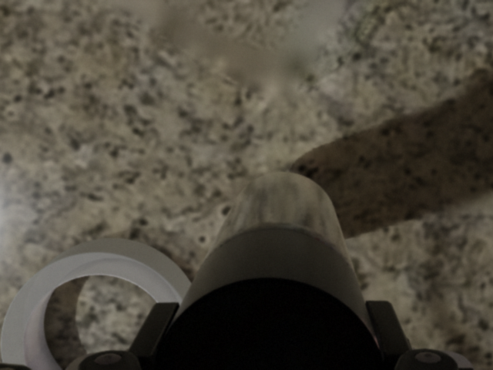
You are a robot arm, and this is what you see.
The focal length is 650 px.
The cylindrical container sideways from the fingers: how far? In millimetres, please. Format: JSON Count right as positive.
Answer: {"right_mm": -9}
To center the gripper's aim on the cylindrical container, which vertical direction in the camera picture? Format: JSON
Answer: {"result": "up"}
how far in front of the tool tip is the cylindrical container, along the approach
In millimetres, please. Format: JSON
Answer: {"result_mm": 54}
